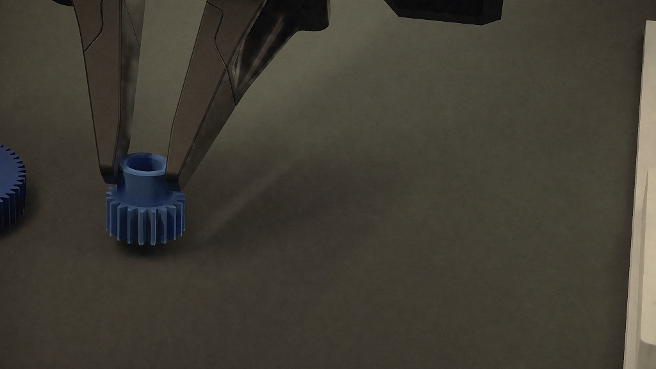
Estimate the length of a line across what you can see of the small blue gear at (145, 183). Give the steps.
True size ≈ 2.6 cm
Edge pixels: (145, 152), (145, 242)
Size in pixels = 242 − 152 = 90 px
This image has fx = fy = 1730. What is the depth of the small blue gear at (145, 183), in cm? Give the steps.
Distance from the camera = focal length × true size / size in pixels = 1730 × 2.6 / 90 = 50.0 cm
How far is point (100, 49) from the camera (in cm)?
48.3
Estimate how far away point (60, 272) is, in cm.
47.7
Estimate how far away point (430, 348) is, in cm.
45.3
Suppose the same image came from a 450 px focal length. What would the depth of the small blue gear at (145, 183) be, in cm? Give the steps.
Distance from the camera = focal length × true size / size in pixels = 450 × 2.6 / 90 = 13.0 cm
